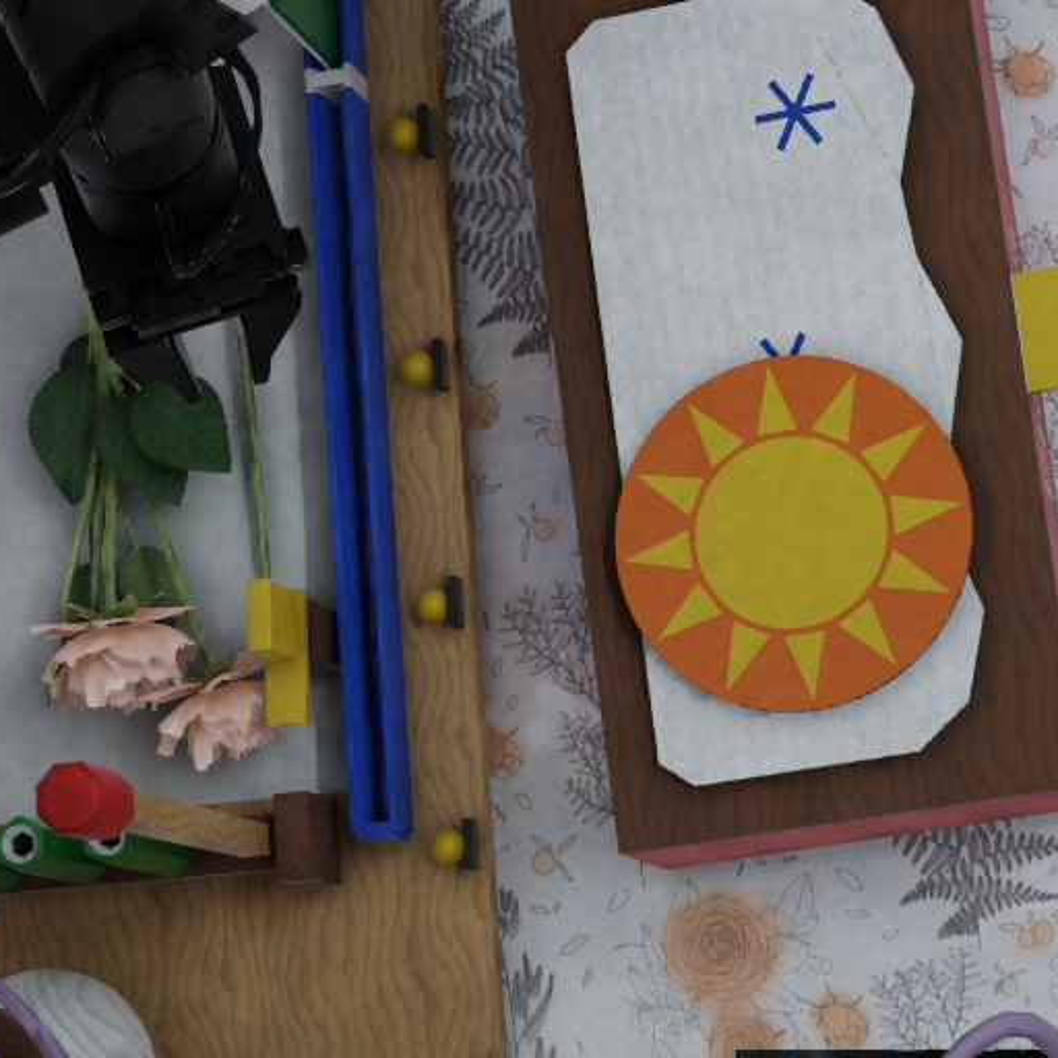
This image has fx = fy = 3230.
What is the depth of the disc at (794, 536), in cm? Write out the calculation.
True size ≈ 13.0 cm
Opposite edges: (794, 355), (794, 712)
Size in the image = 712 - 355 = 357 px
Distance = focal length · true size / size in the image = 3230 · 13.0 / 357 = 117.6 cm
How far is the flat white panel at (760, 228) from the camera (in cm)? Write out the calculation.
True size ≈ 11.7 cm
Opposite edges: (591, 251), (906, 209)
Size in the image = √((906 - 591)² + (251 - 209)²) = 318 px
Distance = focal length · true size / size in the image = 3230 · 11.7 / 318 = 118.8 cm
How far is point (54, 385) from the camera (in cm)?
130.5
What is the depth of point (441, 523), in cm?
128.4
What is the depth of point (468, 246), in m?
1.305
